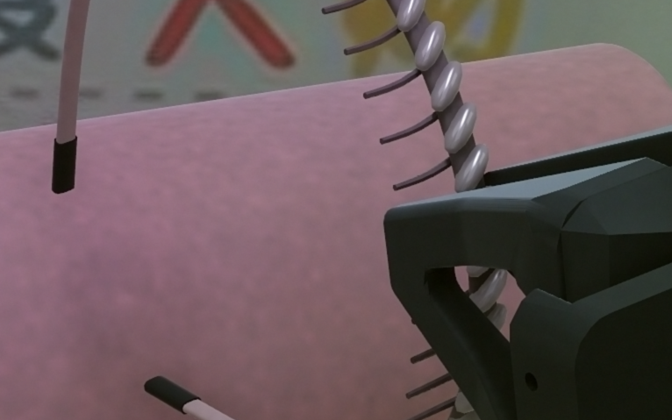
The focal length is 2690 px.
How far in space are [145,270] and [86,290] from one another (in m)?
0.014

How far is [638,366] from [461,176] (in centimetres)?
10.9

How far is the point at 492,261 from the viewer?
380 millimetres

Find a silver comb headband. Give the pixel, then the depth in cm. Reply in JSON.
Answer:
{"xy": [449, 117], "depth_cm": 43.0}

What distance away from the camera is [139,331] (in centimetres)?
57.8

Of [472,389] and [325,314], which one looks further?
[325,314]

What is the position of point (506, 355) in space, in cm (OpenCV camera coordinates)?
(2.6, 2.2, 40.8)

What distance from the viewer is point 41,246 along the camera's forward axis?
1.902ft

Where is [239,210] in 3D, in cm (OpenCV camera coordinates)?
(-2.1, 0.0, 59.5)

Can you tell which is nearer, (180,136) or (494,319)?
(494,319)

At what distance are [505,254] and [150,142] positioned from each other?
247 mm

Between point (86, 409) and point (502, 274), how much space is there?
160 mm

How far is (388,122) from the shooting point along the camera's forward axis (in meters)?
0.622

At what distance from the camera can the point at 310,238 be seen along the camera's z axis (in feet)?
1.954

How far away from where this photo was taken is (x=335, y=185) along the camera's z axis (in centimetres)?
60.4

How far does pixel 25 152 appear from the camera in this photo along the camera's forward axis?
603 millimetres

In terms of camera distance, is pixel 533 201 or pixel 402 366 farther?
pixel 402 366

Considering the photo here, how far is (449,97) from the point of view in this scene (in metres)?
0.428
